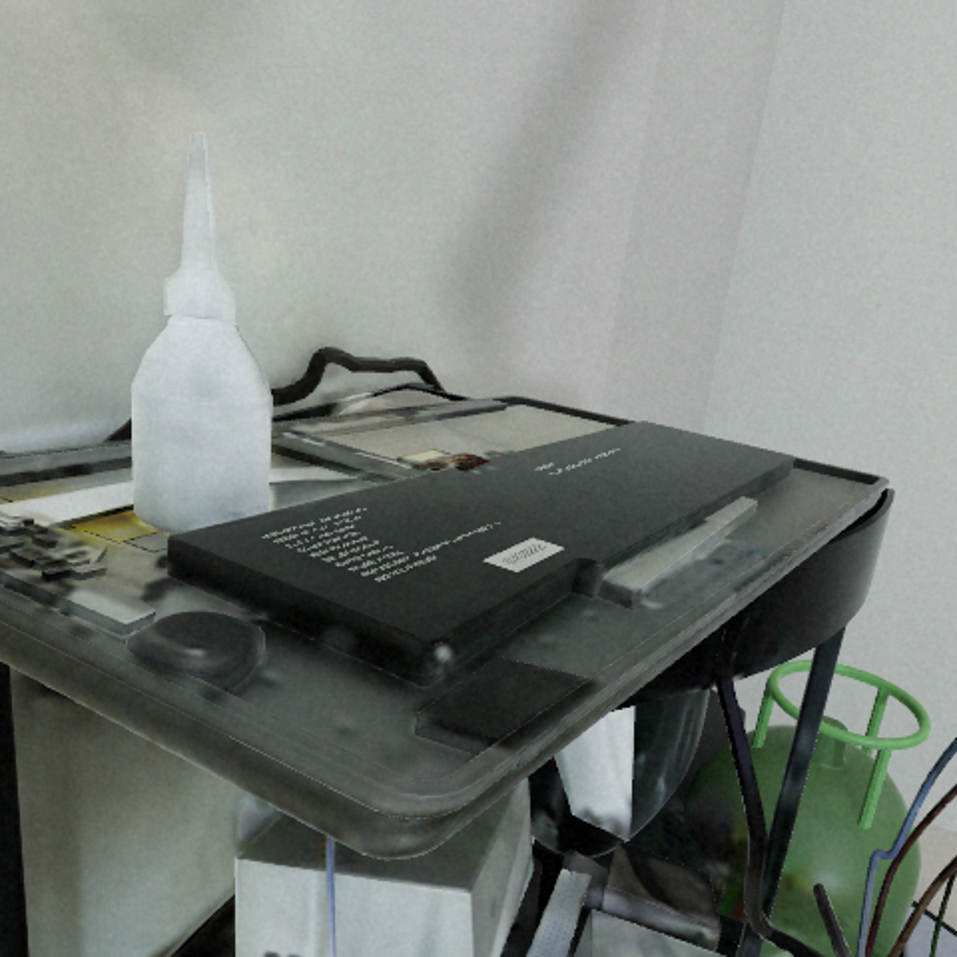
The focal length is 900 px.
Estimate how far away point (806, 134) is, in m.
1.480
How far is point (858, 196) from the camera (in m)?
1.473
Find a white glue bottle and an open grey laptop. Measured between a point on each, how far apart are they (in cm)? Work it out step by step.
White glue bottle: pixel (226, 441), depth ≈ 21.6 cm
Open grey laptop: pixel (509, 637), depth ≈ 19.3 cm
Gap in the image plane ≈ 8.1 cm
Depth gap = 21.6 − 19.3 = 2.3 cm
Total distance = √(gap in the image plane² + depth gap²) = √(8.1² + 2.3²) = 8.4 cm
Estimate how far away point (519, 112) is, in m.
0.612
